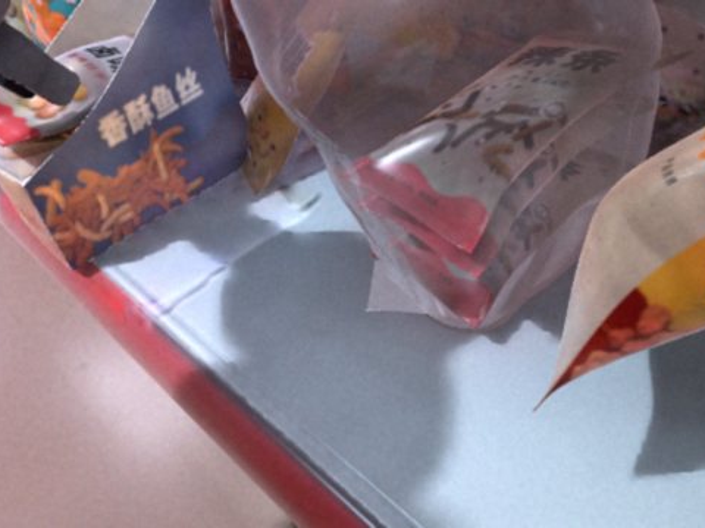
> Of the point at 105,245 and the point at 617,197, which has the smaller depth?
The point at 617,197.
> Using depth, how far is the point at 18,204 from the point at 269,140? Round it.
18 centimeters.
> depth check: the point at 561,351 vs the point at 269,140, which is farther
The point at 269,140.
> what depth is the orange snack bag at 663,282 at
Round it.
26 centimeters.
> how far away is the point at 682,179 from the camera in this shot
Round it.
24 centimeters.
